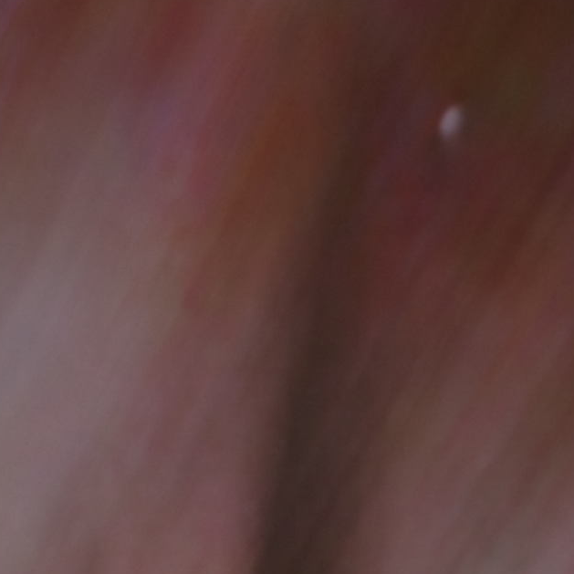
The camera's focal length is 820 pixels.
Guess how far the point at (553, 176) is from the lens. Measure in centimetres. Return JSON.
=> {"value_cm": 12.3}
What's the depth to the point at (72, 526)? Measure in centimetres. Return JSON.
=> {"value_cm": 12.7}
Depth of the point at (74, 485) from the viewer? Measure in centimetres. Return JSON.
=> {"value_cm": 12.7}
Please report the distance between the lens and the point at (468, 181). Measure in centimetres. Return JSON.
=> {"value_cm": 12.2}
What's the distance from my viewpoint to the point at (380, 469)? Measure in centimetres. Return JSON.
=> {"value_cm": 12.8}
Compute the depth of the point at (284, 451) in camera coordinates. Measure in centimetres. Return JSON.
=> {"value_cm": 12.7}
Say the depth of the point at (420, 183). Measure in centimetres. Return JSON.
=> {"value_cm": 12.2}
